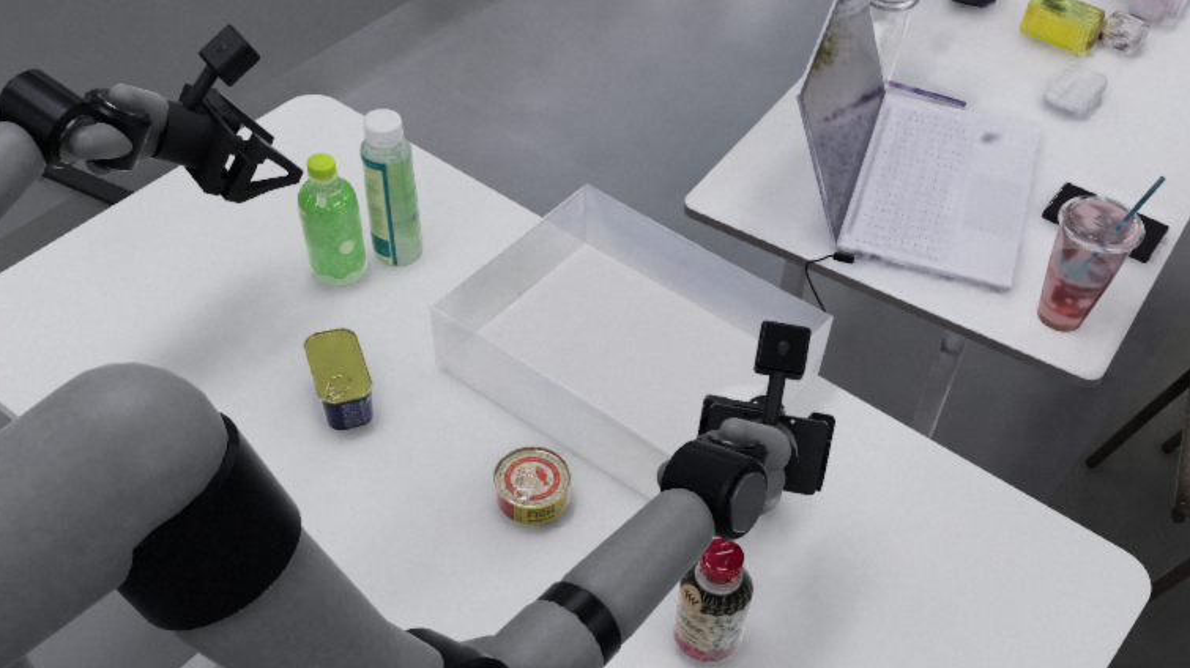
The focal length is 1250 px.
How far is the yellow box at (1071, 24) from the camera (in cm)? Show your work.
Actual size ≈ 11.8 cm
Endpoints: (1027, 7), (1098, 35)
Size in the image = √((1098 - 1027)² + (35 - 7)²) = 76 px
Distance = focal length · actual size / size in the image = 1250 · 11.8 / 76 = 194.1 cm
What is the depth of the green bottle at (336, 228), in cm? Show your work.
Actual size ≈ 6.4 cm
Endpoints: (302, 234), (362, 224)
Size in the image = √((362 - 302)² + (234 - 224)²) = 61 px
Distance = focal length · actual size / size in the image = 1250 · 6.4 / 61 = 131.1 cm
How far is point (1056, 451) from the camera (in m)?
2.376
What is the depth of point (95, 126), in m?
1.060
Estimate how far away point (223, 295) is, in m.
1.389
